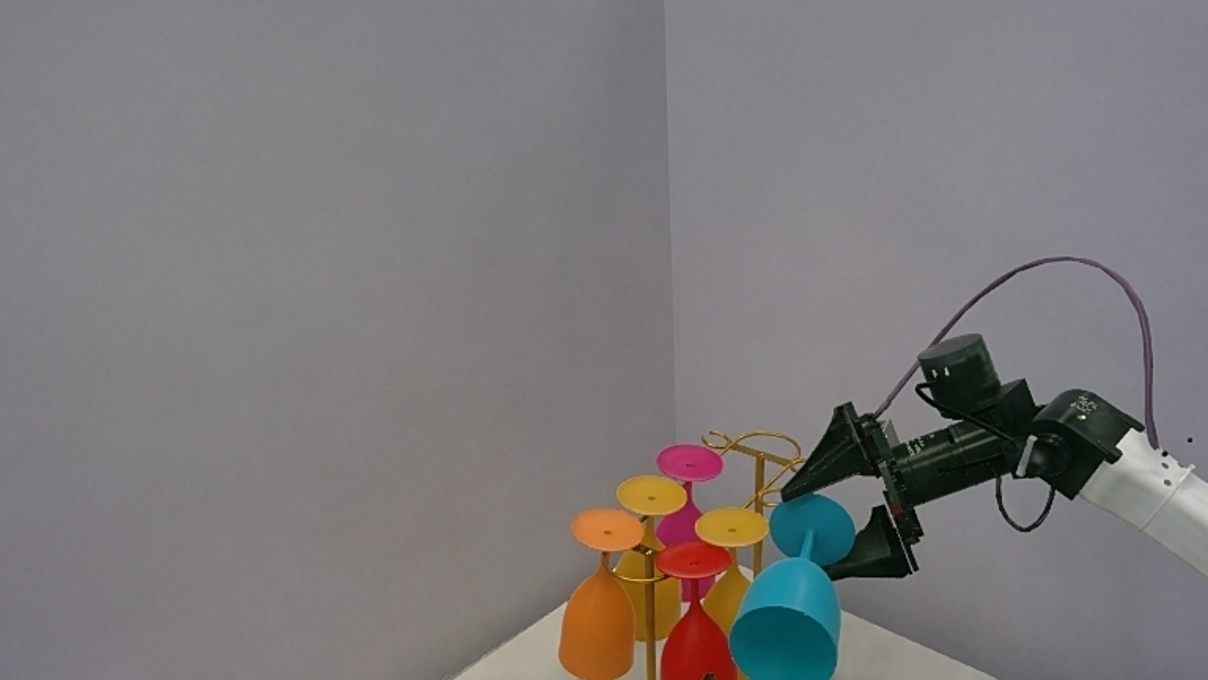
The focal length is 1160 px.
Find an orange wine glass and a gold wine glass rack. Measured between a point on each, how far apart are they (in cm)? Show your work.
Orange wine glass: at (606, 627), depth ≈ 119.3 cm
Gold wine glass rack: at (791, 463), depth ≈ 130.0 cm
Difference across the image ≈ 26.1 cm
Depth difference = 130.0 - 119.3 = 10.7 cm
Straight-line distance = √(difference across the image² + depth difference²) = √(26.1² + 10.7²) = 28.2 cm
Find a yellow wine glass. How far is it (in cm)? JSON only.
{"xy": [651, 493], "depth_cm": 124.5}
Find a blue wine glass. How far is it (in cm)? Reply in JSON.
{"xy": [762, 636], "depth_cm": 93.7}
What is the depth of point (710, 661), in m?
1.126
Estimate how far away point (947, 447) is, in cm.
101.1
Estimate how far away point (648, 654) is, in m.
1.207
